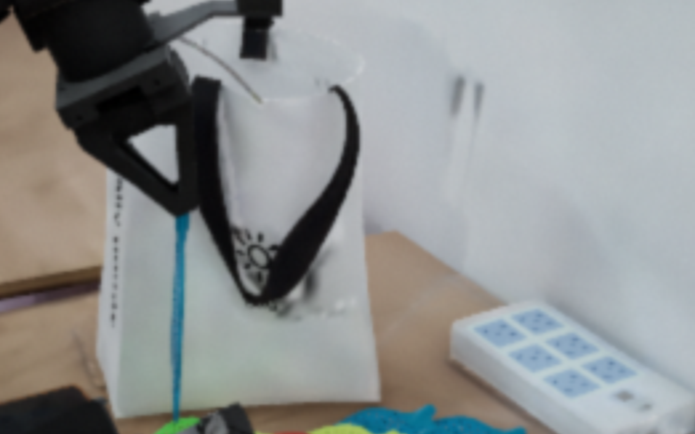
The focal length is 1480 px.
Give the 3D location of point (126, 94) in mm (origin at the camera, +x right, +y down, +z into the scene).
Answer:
(-125, -69, 834)

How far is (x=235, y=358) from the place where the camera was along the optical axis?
110.1 cm

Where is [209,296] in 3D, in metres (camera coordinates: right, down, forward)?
(-0.100, 0.058, 1.067)

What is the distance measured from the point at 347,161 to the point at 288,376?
0.203m

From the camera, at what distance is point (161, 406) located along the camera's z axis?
111.4 cm

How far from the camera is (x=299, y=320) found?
1.081 meters

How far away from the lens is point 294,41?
1145 mm

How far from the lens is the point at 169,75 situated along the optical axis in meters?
0.774

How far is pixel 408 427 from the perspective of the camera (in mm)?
1096

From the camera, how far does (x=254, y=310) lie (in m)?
1.070

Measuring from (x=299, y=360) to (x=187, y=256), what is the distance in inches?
4.94

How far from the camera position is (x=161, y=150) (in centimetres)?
102.6

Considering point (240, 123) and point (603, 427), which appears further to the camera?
point (603, 427)

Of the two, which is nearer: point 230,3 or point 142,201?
point 230,3

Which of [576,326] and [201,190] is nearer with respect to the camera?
[201,190]

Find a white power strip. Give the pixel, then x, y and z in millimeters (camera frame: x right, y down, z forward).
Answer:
(563,352), at (170, 107, 1170)

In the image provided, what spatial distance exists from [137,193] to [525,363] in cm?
33.5

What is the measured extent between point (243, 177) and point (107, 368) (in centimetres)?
23.4
